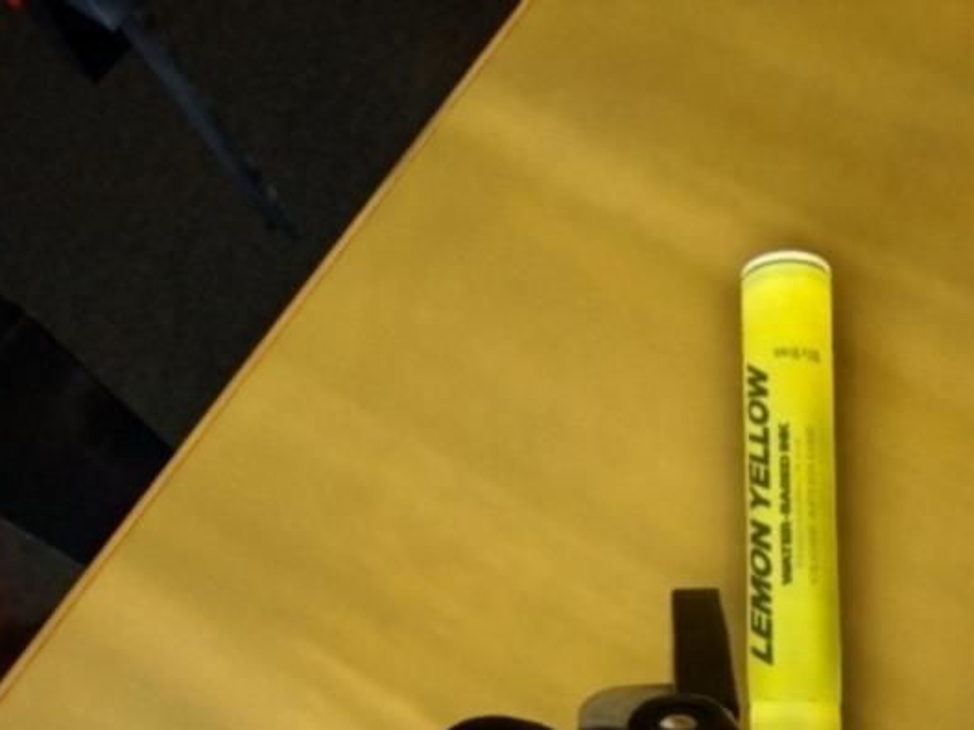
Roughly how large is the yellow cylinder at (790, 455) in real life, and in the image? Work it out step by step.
Actual size ≈ 8.9 cm
Opposite edges: (787, 251), (794, 698)
Apparent size = √((794 − 787)² + (698 − 251)²) = 447 px
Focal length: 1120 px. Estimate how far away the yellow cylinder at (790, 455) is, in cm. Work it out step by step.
Distance = focal length × actual size ÷ apparent size = 1120 × 8.9 ÷ 447 = 22.3 cm
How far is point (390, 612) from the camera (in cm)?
22.0
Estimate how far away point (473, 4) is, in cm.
122.3
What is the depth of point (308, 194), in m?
1.137
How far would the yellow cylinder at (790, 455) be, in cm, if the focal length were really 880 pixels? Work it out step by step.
Distance = focal length × actual size ÷ apparent size = 880 × 8.9 ÷ 447 = 17.5 cm
